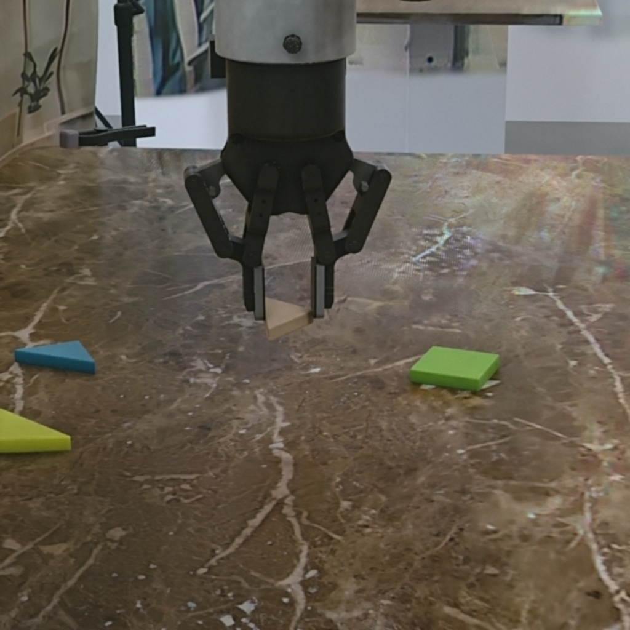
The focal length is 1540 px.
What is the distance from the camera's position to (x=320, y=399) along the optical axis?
100.6cm

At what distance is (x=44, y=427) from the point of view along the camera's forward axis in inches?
37.07

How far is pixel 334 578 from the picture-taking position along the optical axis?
0.783m

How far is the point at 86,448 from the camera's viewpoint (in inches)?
36.84

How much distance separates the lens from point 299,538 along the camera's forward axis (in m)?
0.824

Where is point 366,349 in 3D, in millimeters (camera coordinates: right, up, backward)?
(37, -24, -1092)

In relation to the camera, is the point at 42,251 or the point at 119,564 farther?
the point at 42,251

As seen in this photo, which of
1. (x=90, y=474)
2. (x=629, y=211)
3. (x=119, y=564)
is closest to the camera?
(x=119, y=564)

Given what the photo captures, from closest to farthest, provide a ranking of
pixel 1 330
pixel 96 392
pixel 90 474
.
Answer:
pixel 90 474, pixel 96 392, pixel 1 330

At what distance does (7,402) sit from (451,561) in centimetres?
35.0

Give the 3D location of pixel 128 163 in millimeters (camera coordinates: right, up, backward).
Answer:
(-196, 159, -1616)

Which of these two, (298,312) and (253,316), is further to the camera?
(253,316)

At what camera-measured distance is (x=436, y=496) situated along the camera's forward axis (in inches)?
34.26

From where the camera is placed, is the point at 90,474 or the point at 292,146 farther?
the point at 292,146

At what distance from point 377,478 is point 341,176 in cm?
20.3

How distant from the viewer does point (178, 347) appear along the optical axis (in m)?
1.099

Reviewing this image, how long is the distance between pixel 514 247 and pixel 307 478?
487mm

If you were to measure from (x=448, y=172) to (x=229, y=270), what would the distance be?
0.381m

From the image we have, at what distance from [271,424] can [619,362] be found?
0.850 ft

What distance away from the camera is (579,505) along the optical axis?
85.8 cm

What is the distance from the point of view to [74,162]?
1.626 metres

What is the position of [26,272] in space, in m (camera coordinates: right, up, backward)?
(-0.238, 0.035, -1.267)

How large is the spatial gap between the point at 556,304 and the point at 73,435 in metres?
0.412
